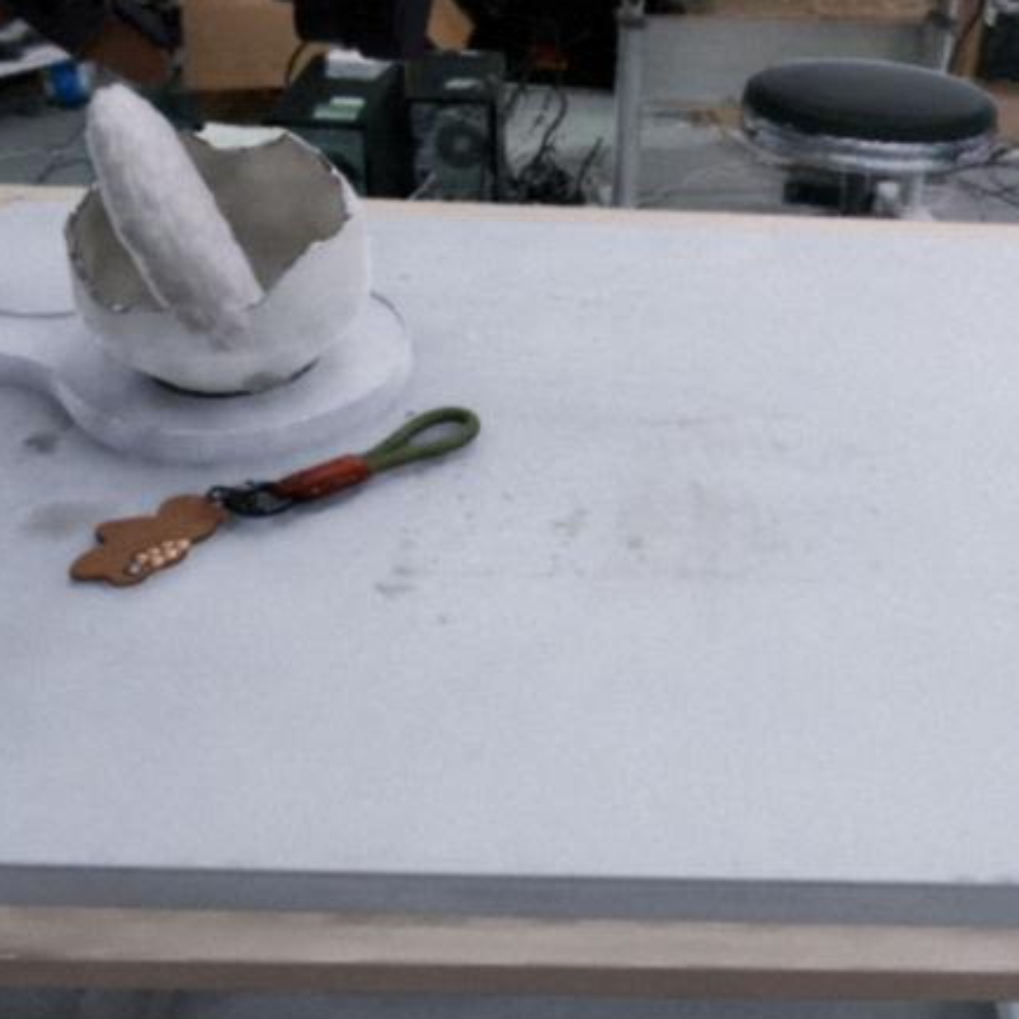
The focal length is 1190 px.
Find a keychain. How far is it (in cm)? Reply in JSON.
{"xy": [144, 535], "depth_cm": 48.4}
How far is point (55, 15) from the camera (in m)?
0.401
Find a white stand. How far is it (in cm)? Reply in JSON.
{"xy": [238, 427], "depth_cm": 54.0}
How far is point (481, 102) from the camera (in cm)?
199.4
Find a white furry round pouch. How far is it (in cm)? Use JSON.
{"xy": [142, 217], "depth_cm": 47.6}
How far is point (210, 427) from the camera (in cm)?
53.9
